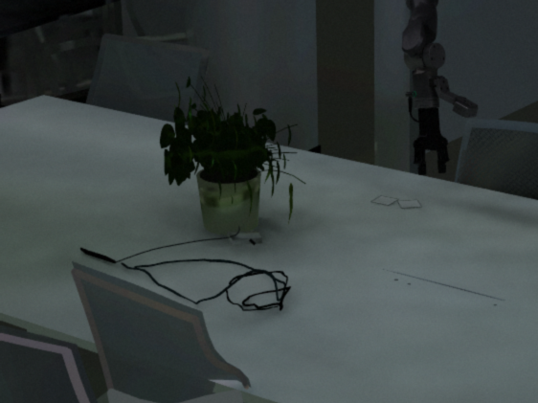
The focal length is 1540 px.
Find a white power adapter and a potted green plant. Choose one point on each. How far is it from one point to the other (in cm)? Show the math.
White power adapter: at (242, 239), depth ≈ 334.1 cm
Potted green plant: at (222, 148), depth ≈ 327.5 cm
Offset in the image plane ≈ 19.8 cm
Depth offset = 334.1 - 327.5 = 6.6 cm
Straight-line distance = sqrt(offset in the image plane^2 + depth offset^2) = sqrt(19.8^2 + 6.6^2) = 20.9 cm
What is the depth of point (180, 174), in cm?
332.0
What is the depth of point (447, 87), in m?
3.457
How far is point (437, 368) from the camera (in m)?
2.758
